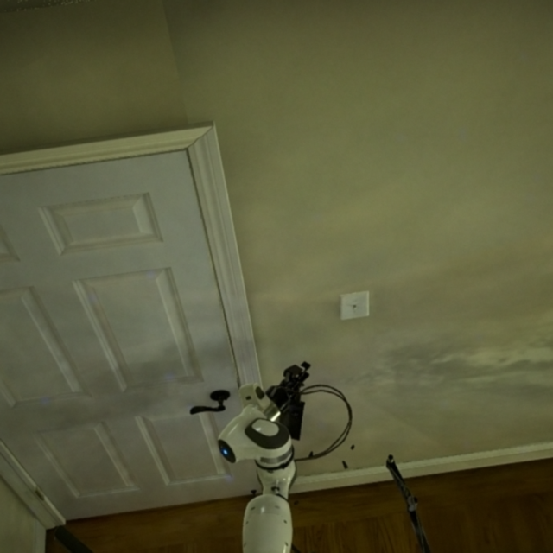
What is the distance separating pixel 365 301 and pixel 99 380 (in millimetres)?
841

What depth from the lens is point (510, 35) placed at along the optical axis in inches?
67.21

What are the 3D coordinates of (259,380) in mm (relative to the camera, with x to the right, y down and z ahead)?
(-52, 324, 2700)

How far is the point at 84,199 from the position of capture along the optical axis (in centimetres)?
194.4

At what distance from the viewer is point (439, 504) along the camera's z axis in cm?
345.4

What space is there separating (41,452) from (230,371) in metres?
0.79

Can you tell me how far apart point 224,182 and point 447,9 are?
60.5 centimetres

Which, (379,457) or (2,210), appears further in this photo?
(379,457)

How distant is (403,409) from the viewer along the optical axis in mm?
3033

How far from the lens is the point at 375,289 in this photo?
239.0 centimetres

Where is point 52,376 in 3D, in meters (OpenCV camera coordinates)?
(-0.662, 0.295, 2.561)

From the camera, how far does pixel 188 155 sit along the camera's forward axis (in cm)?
187.2

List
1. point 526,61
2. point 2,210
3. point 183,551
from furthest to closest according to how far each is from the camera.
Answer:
point 183,551 > point 2,210 > point 526,61

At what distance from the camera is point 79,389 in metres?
2.66

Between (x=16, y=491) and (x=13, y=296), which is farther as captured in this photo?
(x=16, y=491)

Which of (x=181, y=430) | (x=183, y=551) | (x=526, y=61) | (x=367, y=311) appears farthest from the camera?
(x=183, y=551)

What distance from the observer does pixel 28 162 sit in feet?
5.98

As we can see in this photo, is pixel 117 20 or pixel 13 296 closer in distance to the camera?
pixel 117 20

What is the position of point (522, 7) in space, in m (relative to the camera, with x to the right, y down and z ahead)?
(0.468, -0.513, 1.653)

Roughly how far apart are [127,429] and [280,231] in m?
1.12

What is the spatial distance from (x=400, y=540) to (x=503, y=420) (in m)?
0.64

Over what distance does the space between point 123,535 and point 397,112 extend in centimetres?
230.7

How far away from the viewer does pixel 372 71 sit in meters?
1.74
